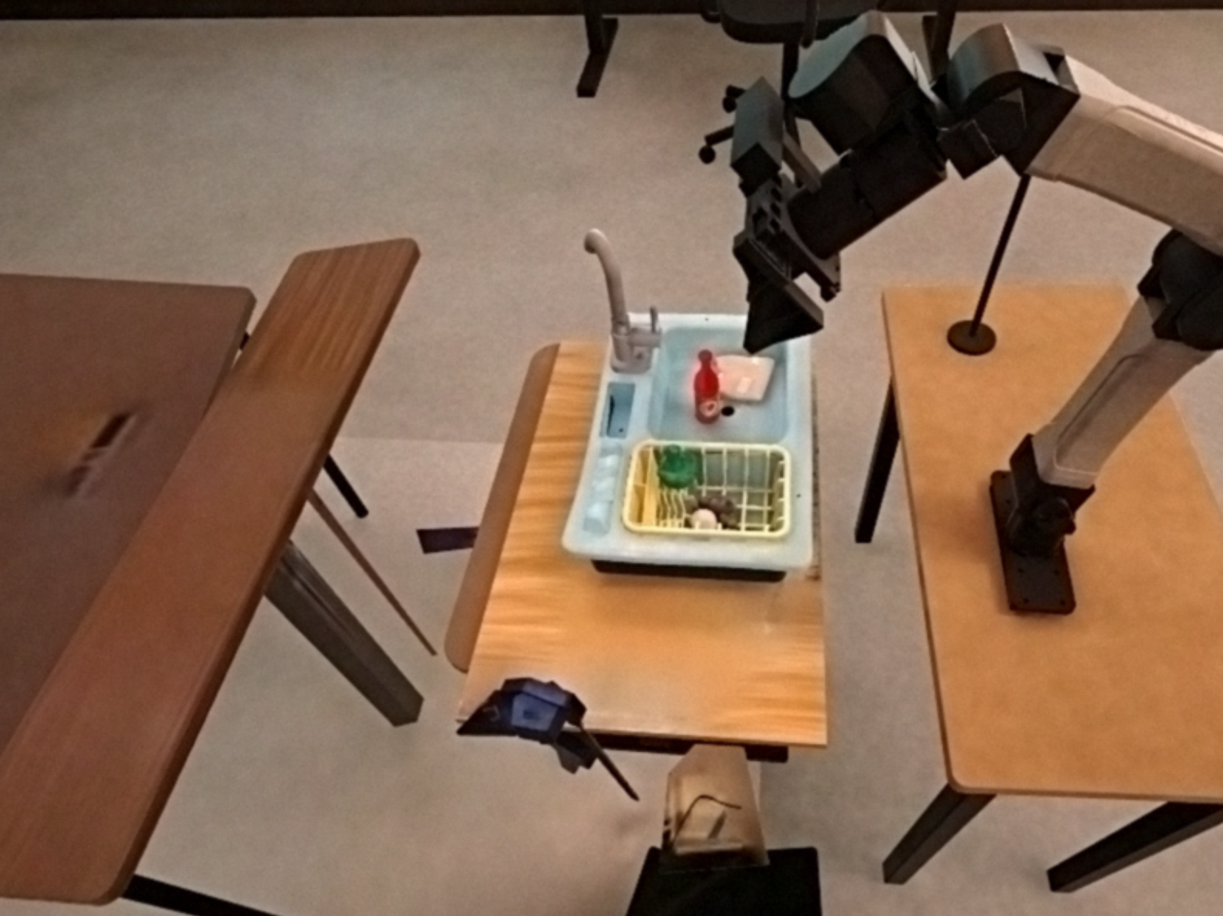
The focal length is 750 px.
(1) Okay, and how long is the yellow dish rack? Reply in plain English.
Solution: Around 18.4 cm, longest side.
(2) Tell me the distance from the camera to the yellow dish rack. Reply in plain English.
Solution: Around 87.0 cm.
